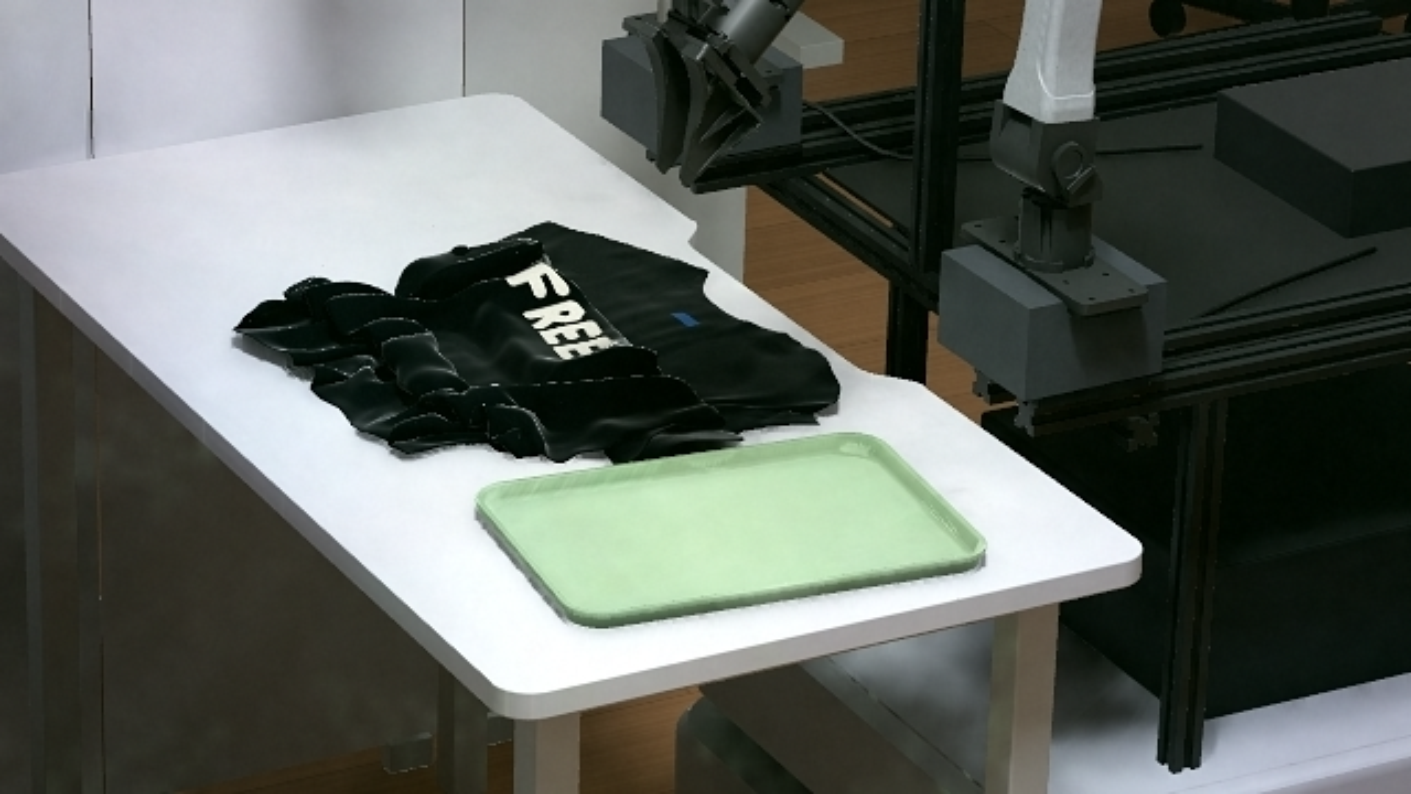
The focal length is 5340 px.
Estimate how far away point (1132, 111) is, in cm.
526.3
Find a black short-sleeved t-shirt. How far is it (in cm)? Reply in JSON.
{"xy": [633, 387], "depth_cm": 459.9}
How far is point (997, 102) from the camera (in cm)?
451.7
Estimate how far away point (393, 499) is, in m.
4.46
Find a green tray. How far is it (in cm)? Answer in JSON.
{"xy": [845, 541], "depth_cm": 440.1}
